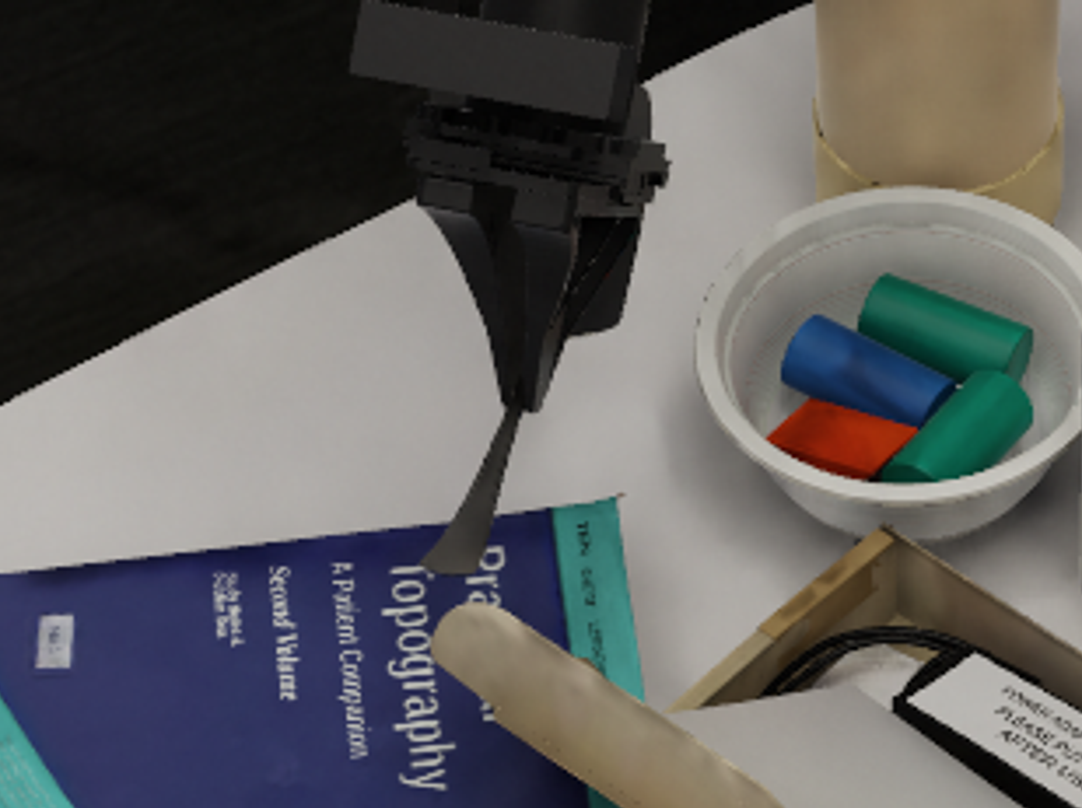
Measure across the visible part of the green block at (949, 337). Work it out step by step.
Real span ≈ 6.4 cm
Opposite edges: (865, 306), (1025, 366)
Span in pixels = √((1025 - 865)² + (366 - 306)²) = 171 px
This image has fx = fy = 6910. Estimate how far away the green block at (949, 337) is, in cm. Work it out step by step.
Depth = focal length × real span / span in pixels = 6910 × 6.4 / 171 = 258.6 cm
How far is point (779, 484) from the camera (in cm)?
254.3
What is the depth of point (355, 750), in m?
2.455
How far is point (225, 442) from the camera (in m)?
2.614
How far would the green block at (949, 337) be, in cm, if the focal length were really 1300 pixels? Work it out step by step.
Depth = focal length × real span / span in pixels = 1300 × 6.4 / 171 = 48.7 cm
